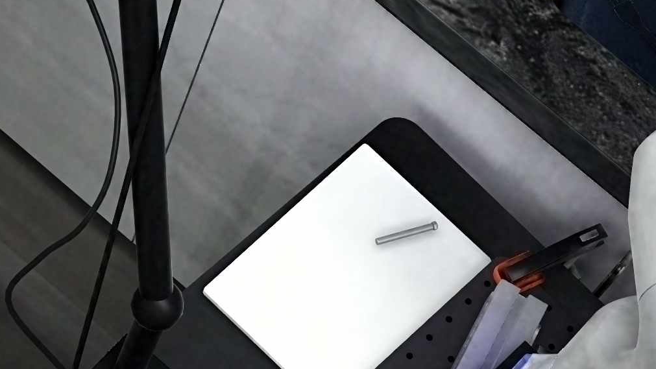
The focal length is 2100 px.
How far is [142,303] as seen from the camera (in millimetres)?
1531

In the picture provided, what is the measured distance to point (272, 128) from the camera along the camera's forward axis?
206.9cm

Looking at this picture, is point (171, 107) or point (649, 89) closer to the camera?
point (649, 89)

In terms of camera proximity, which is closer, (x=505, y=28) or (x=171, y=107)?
(x=505, y=28)

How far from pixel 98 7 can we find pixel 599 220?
1.973ft

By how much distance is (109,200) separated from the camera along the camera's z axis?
94.85 inches

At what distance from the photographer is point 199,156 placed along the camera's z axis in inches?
86.75

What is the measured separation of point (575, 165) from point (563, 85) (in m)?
0.073

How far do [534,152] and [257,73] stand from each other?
330mm

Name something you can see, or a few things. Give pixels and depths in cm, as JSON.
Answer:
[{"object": "clear plastic fork", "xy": [629, 18], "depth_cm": 196.3}]

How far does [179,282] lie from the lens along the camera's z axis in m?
2.550

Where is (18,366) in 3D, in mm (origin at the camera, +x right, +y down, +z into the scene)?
(-362, 213, 2453)

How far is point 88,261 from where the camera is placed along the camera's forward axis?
2534 mm

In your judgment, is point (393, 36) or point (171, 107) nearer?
point (393, 36)

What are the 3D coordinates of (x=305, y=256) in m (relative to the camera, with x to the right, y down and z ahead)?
(-0.019, 0.061, 1.769)

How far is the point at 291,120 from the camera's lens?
6.686 ft

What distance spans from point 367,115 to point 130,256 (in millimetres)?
684

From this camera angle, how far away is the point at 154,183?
145.7 centimetres
